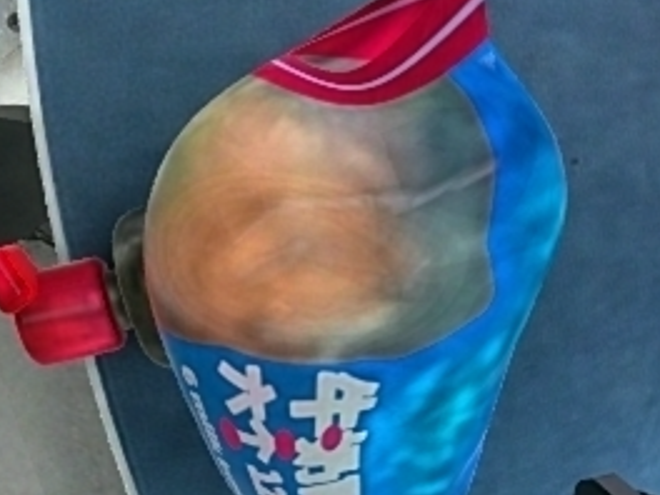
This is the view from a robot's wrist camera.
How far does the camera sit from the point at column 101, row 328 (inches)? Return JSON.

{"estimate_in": 5.7}

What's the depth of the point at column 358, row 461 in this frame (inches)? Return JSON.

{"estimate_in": 4.3}

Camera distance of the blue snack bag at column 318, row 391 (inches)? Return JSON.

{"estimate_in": 4.0}

